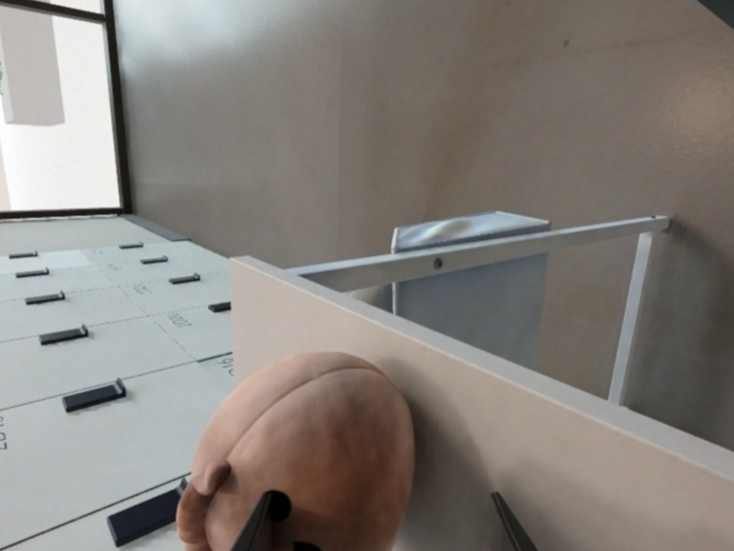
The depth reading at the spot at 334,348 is 22.4 cm.
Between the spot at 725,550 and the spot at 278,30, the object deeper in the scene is the spot at 278,30.
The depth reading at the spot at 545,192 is 92.5 cm.
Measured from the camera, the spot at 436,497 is 18.2 cm away.
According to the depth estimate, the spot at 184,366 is 104.0 cm from the camera.
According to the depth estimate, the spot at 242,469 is 14.5 cm from the camera.
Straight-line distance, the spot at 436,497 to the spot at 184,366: 97.4 cm.
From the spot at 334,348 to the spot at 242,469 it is 8.6 cm.
